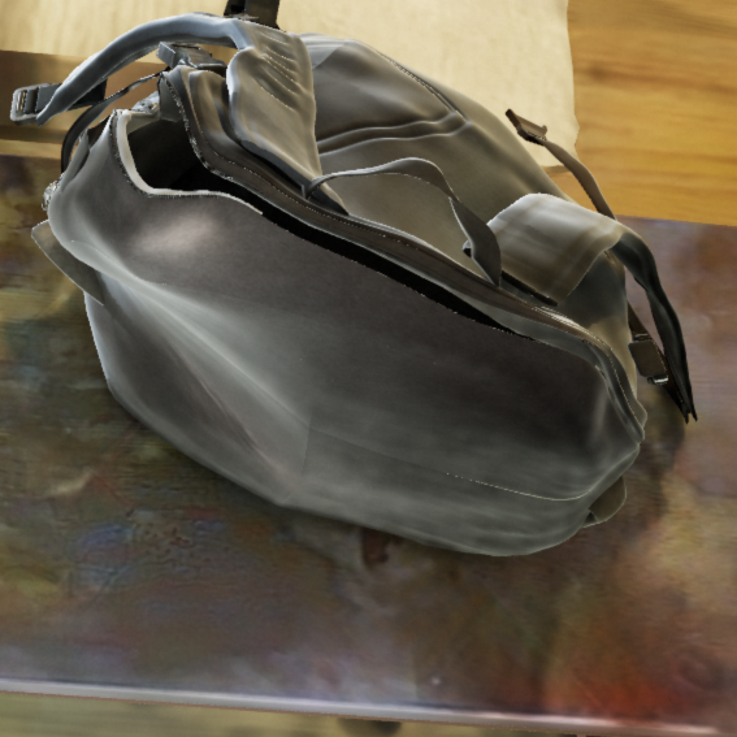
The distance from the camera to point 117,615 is 2.10 m.
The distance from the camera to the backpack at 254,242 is 1.83 m.
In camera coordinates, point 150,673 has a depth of 2.09 m.
